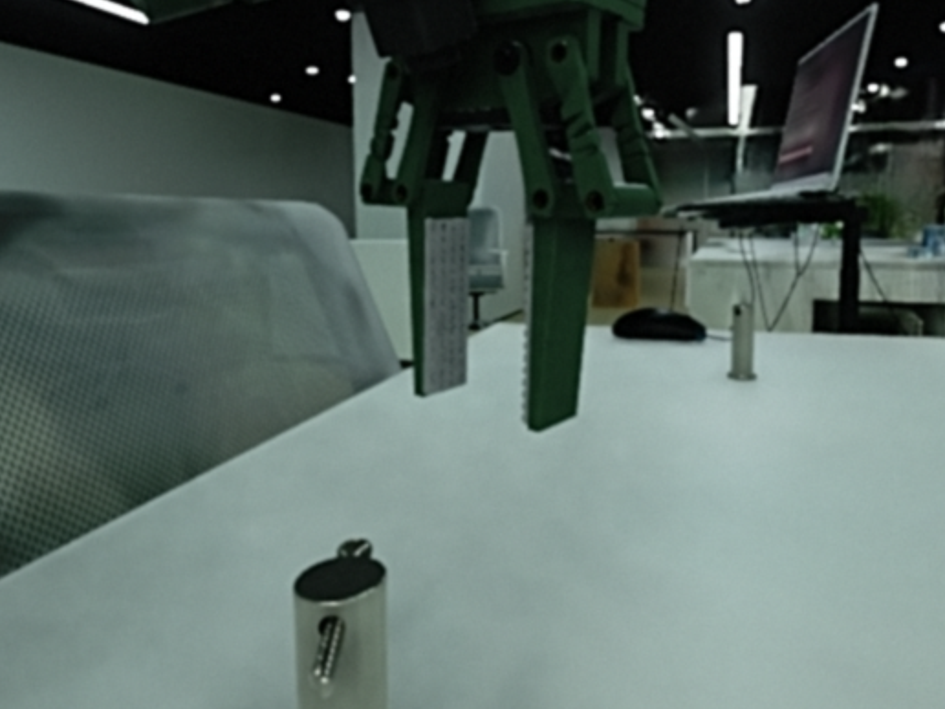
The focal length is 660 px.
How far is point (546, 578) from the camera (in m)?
0.27
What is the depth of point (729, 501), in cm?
33.7
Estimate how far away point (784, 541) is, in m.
0.29
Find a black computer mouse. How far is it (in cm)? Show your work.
Position in the image: (652, 319)
Edges: (613, 323), (702, 325)
Size in pixels = √((702 − 613)² + (325 − 323)²) = 89 px
Physical size ≈ 10.4 cm
Distance = focal length × physical size / size in pixels = 660 × 10.4 / 89 = 77.1 cm
